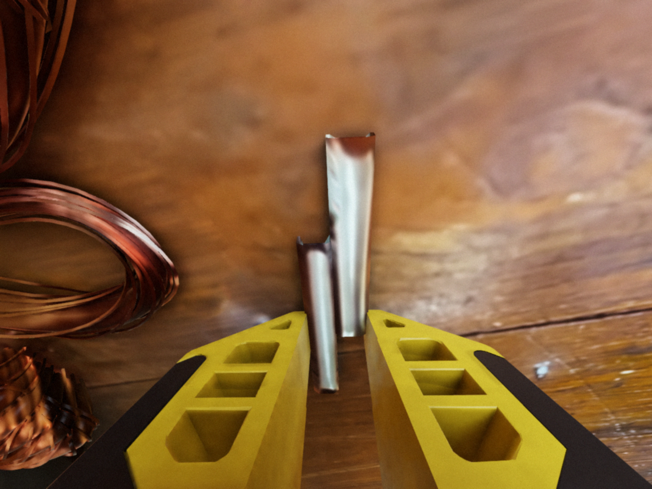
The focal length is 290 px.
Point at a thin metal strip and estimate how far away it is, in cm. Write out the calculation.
Position in the image: (355, 241)
Edge pixels: (330, 234), (371, 234)
Apparent span = 371 - 330 = 41 px
Real span ≈ 1.1 cm
Depth = focal length * real span / apparent span = 290 * 1.1 / 41 = 7.8 cm
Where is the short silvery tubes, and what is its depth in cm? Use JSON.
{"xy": [311, 255], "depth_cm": 7.5}
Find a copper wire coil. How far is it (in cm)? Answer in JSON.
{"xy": [110, 223], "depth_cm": 6.7}
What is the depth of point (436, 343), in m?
0.069
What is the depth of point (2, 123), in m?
0.049
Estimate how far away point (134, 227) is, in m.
0.070
